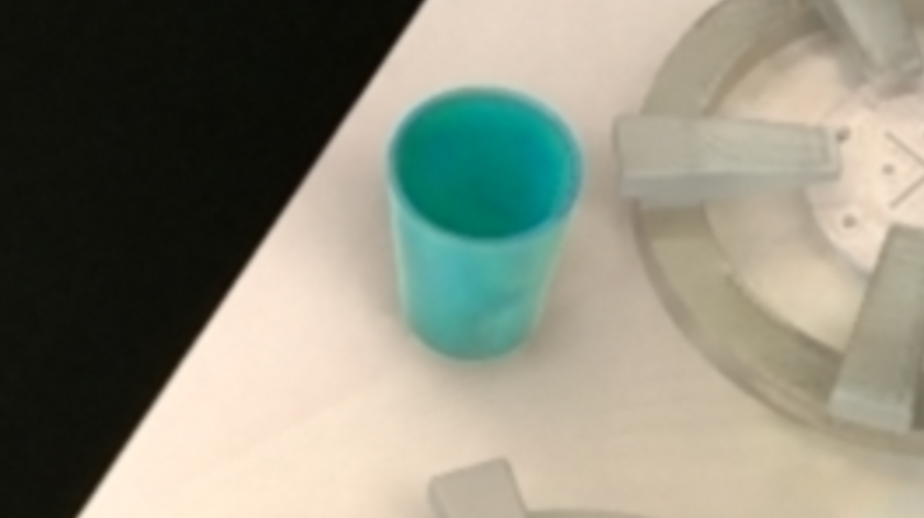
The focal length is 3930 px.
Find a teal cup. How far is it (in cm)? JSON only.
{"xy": [470, 183], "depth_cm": 84.6}
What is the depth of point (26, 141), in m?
1.491
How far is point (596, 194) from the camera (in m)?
0.873
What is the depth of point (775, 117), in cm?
88.2
